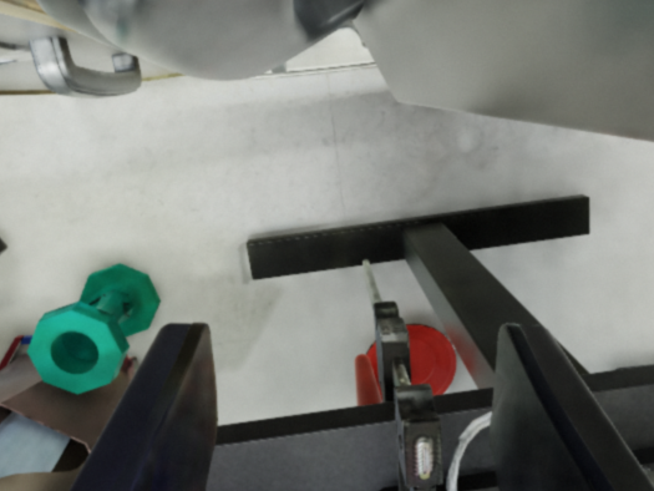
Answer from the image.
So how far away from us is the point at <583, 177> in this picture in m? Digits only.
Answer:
0.986
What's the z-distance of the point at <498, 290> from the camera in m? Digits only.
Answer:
0.637
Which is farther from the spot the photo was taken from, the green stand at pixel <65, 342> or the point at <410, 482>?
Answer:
green stand at pixel <65, 342>
